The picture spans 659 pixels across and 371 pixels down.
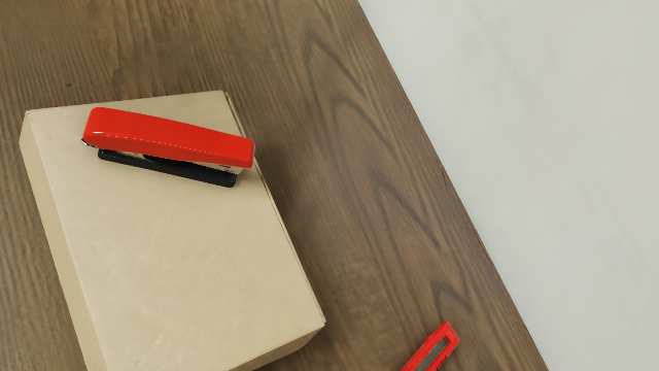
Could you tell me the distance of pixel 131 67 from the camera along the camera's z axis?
19.06 inches

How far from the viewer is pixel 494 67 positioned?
545 mm

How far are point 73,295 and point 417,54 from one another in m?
0.481

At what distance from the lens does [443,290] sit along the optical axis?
538mm

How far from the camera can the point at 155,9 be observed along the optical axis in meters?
0.529

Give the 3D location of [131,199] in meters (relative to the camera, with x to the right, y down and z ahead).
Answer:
(-0.126, 0.009, 0.320)

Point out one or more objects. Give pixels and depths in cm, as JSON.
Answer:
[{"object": "red box cutter", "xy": [434, 350], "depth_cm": 48.9}]

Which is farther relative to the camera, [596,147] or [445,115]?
[445,115]

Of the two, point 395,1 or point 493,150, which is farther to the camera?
point 395,1

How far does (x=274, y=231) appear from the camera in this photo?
1.176 ft

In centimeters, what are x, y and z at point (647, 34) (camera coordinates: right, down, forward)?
(26.6, -12.6, 42.2)

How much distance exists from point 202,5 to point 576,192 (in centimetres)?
44.2

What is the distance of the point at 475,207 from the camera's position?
600 millimetres

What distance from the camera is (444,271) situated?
55.1cm

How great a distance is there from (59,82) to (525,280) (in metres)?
0.510

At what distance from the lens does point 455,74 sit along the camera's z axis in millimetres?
589

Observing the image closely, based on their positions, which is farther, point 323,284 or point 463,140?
point 463,140

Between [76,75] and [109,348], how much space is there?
0.280 meters
